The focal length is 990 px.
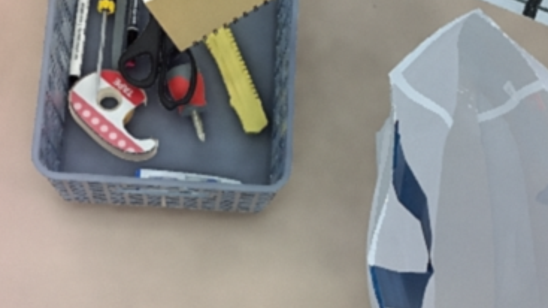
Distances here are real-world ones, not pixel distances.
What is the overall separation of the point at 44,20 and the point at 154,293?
0.965 ft

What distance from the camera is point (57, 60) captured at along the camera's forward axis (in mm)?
911

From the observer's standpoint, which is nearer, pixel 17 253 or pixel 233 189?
pixel 233 189

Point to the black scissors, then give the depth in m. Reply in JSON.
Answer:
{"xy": [144, 42], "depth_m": 0.960}

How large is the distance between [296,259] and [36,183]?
258 millimetres

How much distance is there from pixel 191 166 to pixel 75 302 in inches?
6.62

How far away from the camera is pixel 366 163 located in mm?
996

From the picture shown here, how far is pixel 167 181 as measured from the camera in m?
0.842

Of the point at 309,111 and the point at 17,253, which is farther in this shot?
the point at 309,111

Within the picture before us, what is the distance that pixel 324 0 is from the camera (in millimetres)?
1037

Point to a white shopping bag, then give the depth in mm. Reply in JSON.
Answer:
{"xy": [514, 222], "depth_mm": 936}

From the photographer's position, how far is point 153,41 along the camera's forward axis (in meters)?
0.961

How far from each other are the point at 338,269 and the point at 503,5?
0.438 m

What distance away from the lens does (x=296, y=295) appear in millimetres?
955

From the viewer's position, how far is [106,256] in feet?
3.106

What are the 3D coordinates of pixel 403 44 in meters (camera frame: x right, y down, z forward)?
(0.137, -0.116, 1.034)

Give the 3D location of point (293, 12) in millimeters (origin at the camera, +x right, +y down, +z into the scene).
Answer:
(18, -127, 893)

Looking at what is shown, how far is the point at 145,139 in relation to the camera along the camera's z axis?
97.7cm
